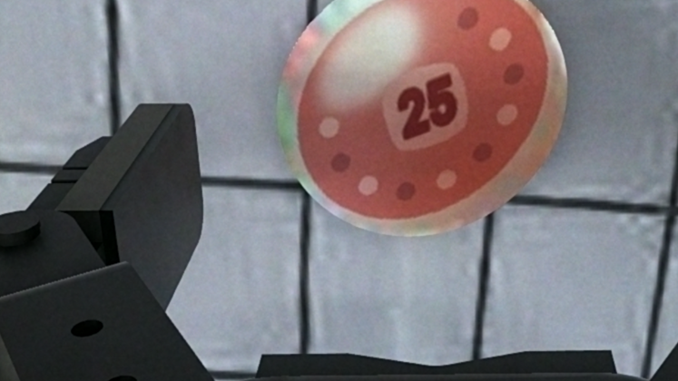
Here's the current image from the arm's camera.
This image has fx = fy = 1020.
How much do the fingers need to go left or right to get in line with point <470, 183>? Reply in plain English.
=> For the fingers to line up with point <470, 183>, the hand should shift 0.5 cm right.
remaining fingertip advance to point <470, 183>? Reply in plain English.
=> The approach depth from the fingertips to point <470, 183> is about 1.9 cm.
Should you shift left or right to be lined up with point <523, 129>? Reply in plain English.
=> Horizontally, point <523, 129> is offset from the gripper to the right.
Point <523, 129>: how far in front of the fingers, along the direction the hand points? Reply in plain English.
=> Along the gripper's pointing direction, point <523, 129> lies ahead of the fingertips by 1.9 cm.
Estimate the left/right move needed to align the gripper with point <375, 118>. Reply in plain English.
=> Measured sideways from the fingers, the position of point <375, 118> is 1.1 cm left.
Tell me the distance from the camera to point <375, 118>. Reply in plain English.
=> Point <375, 118> lies at roughly 17.3 cm from the camera.
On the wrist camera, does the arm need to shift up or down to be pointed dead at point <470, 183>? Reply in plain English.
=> In the wrist camera image, pointing straight at point <470, 183> requires the gripper to move down.
